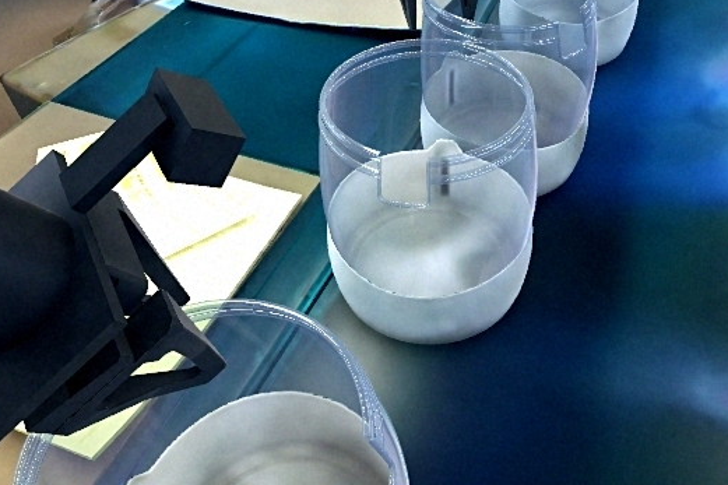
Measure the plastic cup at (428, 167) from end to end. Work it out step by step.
True span ~ 23.3 cm
Edges: (428, 39), (428, 343)
Apparent span = 343 - 39 = 304 px
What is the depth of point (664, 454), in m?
0.437
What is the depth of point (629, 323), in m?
0.514
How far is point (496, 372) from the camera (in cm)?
48.6
